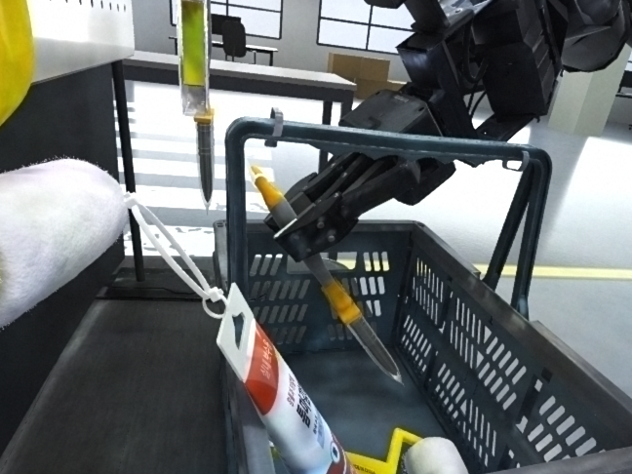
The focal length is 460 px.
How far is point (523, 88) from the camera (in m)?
0.338
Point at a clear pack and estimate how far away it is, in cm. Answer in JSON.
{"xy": [191, 49], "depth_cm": 27.0}
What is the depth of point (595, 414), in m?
0.254
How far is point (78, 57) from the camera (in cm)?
29.3
